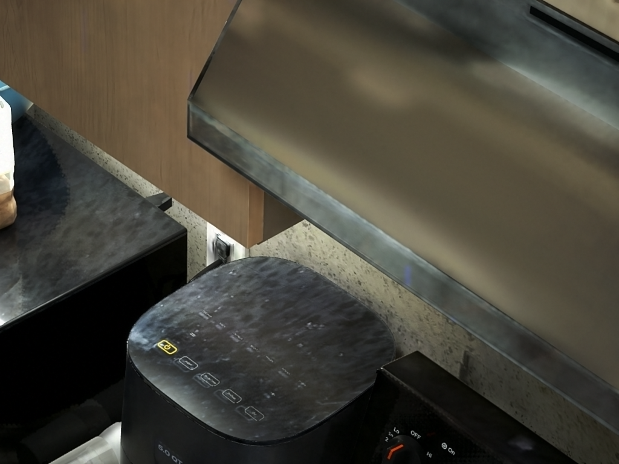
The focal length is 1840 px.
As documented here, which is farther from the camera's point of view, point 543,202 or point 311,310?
point 311,310

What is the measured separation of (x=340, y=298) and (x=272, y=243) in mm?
146

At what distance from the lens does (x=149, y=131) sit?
1669 millimetres

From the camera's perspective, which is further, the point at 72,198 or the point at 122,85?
the point at 72,198

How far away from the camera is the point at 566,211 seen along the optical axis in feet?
4.01

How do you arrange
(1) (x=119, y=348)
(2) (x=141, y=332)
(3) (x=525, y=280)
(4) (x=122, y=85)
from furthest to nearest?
1. (1) (x=119, y=348)
2. (2) (x=141, y=332)
3. (4) (x=122, y=85)
4. (3) (x=525, y=280)

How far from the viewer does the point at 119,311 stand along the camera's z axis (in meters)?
2.13

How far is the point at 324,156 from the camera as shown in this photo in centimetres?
129.6

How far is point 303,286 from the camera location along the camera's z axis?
2.05 metres

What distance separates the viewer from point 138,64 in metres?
1.64

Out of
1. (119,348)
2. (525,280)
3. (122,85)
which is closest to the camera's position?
(525,280)

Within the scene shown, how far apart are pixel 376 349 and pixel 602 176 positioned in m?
0.77

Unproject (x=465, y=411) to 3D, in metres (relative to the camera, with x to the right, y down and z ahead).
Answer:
(0.156, 0.180, 1.841)

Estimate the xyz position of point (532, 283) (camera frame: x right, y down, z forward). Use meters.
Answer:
(0.144, 0.033, 1.194)

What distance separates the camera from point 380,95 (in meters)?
1.32

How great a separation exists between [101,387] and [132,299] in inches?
4.74

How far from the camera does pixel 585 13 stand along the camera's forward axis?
1230mm

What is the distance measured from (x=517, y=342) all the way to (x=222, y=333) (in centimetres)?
82.7

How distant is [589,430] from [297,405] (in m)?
0.30

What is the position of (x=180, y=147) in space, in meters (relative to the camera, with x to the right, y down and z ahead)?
(-0.115, -0.076, 1.643)

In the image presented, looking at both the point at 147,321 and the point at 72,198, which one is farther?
the point at 72,198

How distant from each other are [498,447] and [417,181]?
0.60m

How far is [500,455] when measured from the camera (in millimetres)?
1794
